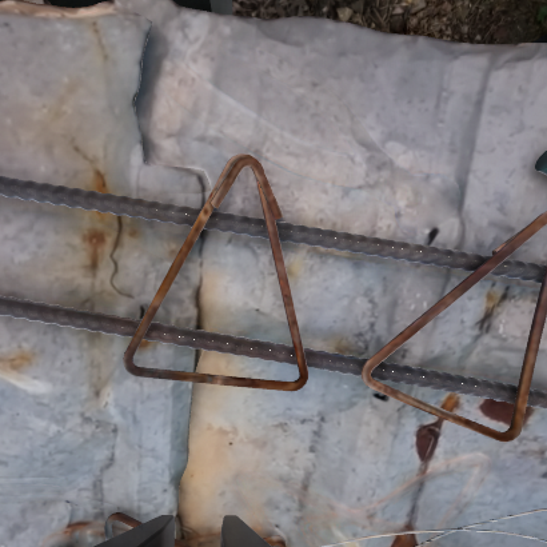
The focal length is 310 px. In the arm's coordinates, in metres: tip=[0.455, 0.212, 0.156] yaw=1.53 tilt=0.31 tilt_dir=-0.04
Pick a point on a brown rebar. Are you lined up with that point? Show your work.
Brown rebar: pixel (119, 327)
Where the gripper would land: (224, 341)
Error right in the image: about -0.059 m
Error up in the image: about 0.026 m
Image right, in the arm's axes = (cos(yaw), sin(yaw)) = (cos(1.53), sin(1.53)) = (0.041, 0.999)
Image up, in the arm's axes = (-sin(yaw), cos(yaw)) = (-0.999, 0.041)
Move = error right * image right + error up * image up = -0.059 * (0.041, 0.999) + 0.026 * (-0.999, 0.041) = (-0.028, -0.058) m
New position = tip + move = (0.455, 0.212) + (-0.028, -0.058) = (0.427, 0.154) m
Distance to move = sqrt((-0.028)^2 + (-0.058)^2) = 0.064 m
Lined up (within 0.02 m)? 0.064 >= 0.02, so no
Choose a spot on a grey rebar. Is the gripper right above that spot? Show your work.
Grey rebar: pixel (108, 200)
Where the gripper would land: (224, 341)
Error right in the image: about -0.061 m
Error up in the image: about 0.099 m
Image right, in the arm's axes = (cos(yaw), sin(yaw)) = (cos(1.53), sin(1.53)) = (0.041, 0.999)
Image up, in the arm's axes = (-sin(yaw), cos(yaw)) = (-0.999, 0.041)
Move = error right * image right + error up * image up = -0.061 * (0.041, 0.999) + 0.099 * (-0.999, 0.041) = (-0.101, -0.057) m
New position = tip + move = (0.455, 0.212) + (-0.101, -0.057) = (0.354, 0.155) m
Distance to move = sqrt((-0.101)^2 + (-0.057)^2) = 0.116 m
Lined up (within 0.02 m)? 0.116 >= 0.02, so no
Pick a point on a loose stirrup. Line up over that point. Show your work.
Loose stirrup: pixel (232, 174)
Where the gripper would land: (224, 341)
Error right in the image: about 0.007 m
Error up in the image: about 0.112 m
Image right, in the arm's axes = (cos(yaw), sin(yaw)) = (cos(1.53), sin(1.53)) = (0.041, 0.999)
Image up, in the arm's axes = (-sin(yaw), cos(yaw)) = (-0.999, 0.041)
Move = error right * image right + error up * image up = 0.007 * (0.041, 0.999) + 0.112 * (-0.999, 0.041) = (-0.112, 0.012) m
New position = tip + move = (0.455, 0.212) + (-0.112, 0.012) = (0.343, 0.224) m
Distance to move = sqrt((-0.112)^2 + 0.012^2) = 0.113 m
Lined up before the move (within 0.02 m)? 0.113 >= 0.02, so no
